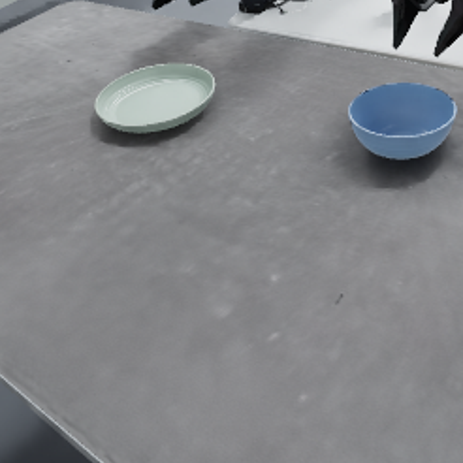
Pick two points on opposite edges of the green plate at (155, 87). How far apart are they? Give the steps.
Physical size ≈ 19.7 cm
Endpoints: (96, 110), (214, 86)
Size in pixels = sqrt((214 - 96)^2 + (110 - 86)^2) = 120 px
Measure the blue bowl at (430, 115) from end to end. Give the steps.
Physical size ≈ 13.2 cm
Endpoints: (350, 121), (453, 121)
Size in pixels = 453 - 350 = 103 px
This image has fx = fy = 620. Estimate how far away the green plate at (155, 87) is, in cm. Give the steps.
Distance from the camera = focal length * physical size / size in pixels = 620 * 19.7 / 120 = 101.8 cm
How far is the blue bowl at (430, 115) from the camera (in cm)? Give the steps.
Distance from the camera = focal length * physical size / size in pixels = 620 * 13.2 / 103 = 79.5 cm
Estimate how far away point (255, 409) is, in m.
0.56
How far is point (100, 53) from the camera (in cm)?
124.5
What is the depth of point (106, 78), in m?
1.15
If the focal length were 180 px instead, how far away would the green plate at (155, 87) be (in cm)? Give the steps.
Distance from the camera = focal length * physical size / size in pixels = 180 * 19.7 / 120 = 29.6 cm
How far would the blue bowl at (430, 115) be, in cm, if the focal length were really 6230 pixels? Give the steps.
Distance from the camera = focal length * physical size / size in pixels = 6230 * 13.2 / 103 = 798.4 cm
